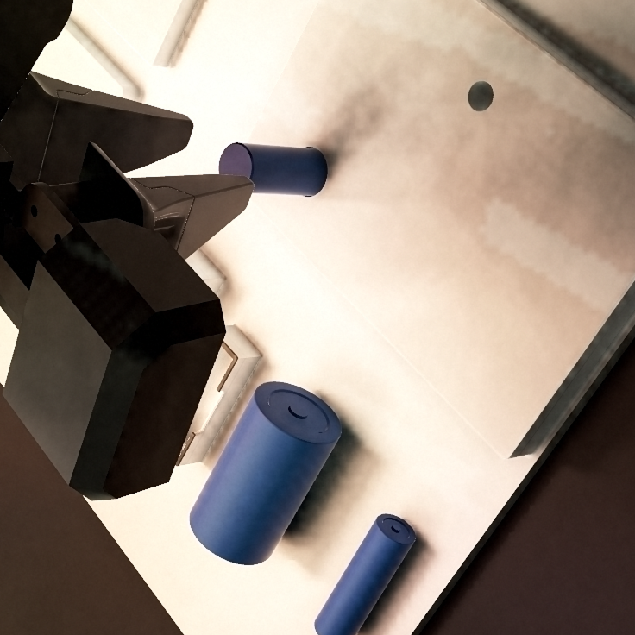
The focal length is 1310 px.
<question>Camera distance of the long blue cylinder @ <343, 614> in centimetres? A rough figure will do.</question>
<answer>Roughly 44 cm.</answer>
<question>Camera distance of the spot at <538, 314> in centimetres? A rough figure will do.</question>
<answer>Roughly 39 cm.</answer>
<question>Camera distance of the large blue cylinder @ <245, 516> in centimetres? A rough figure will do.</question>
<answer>Roughly 45 cm.</answer>
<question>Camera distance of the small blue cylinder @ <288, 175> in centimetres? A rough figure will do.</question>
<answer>Roughly 43 cm.</answer>
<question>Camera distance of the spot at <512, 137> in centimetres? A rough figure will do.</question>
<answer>Roughly 39 cm.</answer>
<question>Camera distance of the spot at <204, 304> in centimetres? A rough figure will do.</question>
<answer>Roughly 30 cm.</answer>
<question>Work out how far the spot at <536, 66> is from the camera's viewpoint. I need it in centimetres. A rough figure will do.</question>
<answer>Roughly 38 cm.</answer>
